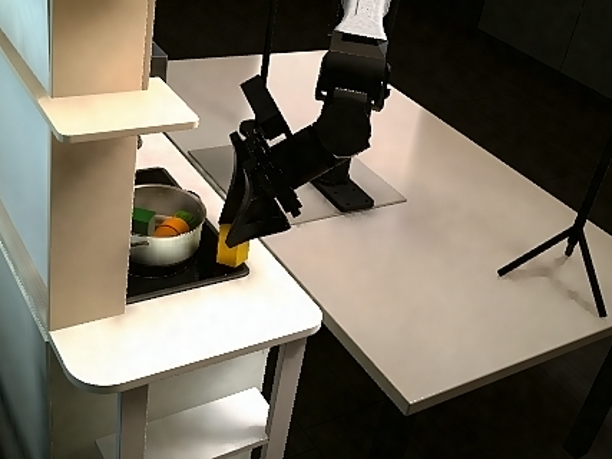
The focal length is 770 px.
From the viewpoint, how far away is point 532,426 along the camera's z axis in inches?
62.70

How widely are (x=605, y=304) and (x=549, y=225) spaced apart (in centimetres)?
23.1

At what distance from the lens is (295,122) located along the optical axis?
163.5 centimetres

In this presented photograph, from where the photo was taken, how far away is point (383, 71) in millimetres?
863

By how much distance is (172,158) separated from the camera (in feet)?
3.829

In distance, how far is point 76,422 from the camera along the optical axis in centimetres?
90.9

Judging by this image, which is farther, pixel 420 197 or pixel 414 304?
pixel 420 197

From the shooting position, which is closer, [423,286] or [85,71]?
[85,71]

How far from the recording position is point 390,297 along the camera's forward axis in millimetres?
1167

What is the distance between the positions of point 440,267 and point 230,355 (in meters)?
0.523

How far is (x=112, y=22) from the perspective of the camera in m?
0.669

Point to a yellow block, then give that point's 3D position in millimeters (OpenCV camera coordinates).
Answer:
[230,257], at (-92, 34, 939)

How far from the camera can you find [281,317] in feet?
2.927

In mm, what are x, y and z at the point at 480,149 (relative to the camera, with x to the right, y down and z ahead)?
(378, -172, 1664)

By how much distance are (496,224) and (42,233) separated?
0.846 meters

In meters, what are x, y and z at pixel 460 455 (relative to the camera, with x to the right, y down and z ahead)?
(0.301, 0.440, 1.498)

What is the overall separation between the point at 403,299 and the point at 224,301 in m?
0.362

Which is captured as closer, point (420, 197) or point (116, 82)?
point (116, 82)
